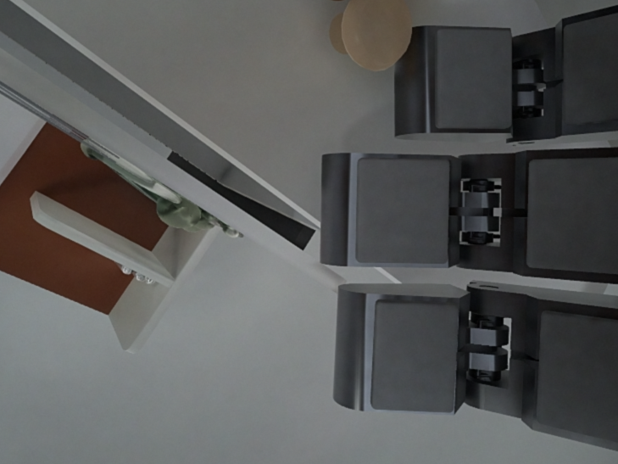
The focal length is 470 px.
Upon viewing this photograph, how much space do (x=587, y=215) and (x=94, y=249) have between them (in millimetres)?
506

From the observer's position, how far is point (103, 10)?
96 millimetres

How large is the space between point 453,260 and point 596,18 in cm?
7.0

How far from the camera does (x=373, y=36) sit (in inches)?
4.39

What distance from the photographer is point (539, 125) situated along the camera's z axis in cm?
13.2

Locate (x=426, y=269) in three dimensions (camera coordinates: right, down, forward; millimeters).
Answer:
(43, 14, 172)

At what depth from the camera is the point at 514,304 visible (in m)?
0.12

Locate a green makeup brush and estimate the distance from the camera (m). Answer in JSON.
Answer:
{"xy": [159, 189], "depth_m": 0.379}

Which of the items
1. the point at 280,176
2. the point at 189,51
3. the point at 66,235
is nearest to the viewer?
the point at 189,51

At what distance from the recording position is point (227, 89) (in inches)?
4.52

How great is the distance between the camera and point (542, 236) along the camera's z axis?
0.363 feet

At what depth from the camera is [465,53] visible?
121 millimetres

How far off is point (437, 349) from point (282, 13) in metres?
0.09

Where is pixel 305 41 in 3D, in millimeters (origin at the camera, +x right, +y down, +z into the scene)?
(-1, -51, 122)

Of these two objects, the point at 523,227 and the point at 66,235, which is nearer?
the point at 523,227

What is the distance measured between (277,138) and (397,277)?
0.07 m

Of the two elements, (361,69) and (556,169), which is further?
(361,69)

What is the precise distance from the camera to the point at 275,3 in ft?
0.38
